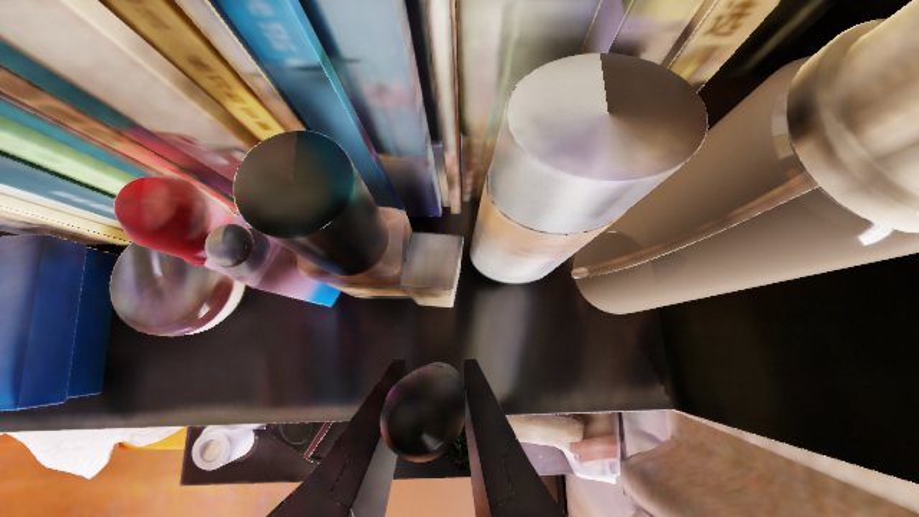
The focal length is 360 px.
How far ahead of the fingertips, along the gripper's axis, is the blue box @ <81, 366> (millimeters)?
19 mm.
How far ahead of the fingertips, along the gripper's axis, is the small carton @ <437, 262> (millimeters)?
9 mm.
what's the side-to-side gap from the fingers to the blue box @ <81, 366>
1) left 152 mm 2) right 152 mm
1
